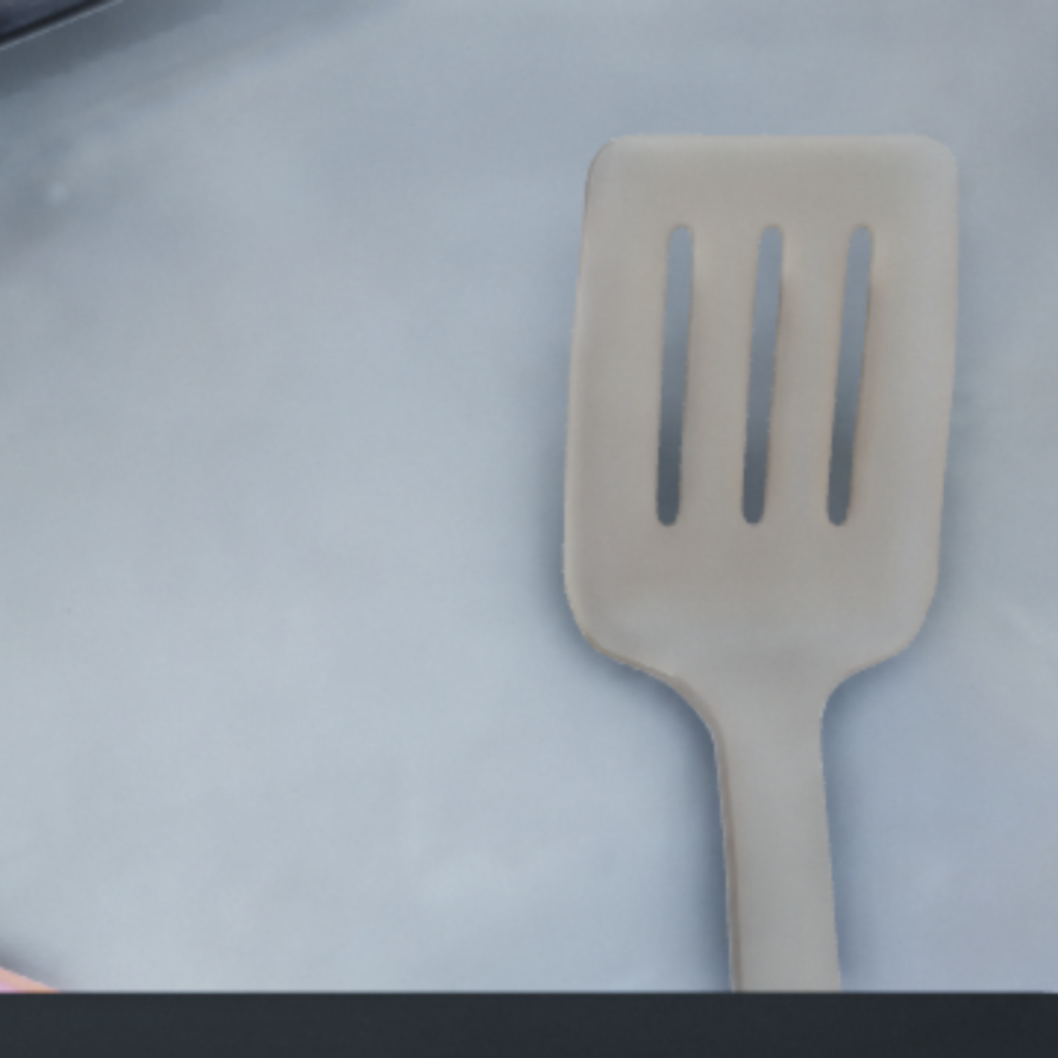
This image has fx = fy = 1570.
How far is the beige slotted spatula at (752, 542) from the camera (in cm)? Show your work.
Real size ≈ 15.7 cm
Opposite edges: (731, 969), (773, 135)
Size in the image = sqrt((773 - 731)^2 + (969 - 135)^2) = 835 px
Distance from the camera = focal length * real size / size in the image = 1570 * 15.7 / 835 = 29.5 cm
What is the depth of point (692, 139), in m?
0.294
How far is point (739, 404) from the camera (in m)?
0.307
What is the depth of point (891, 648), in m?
0.319
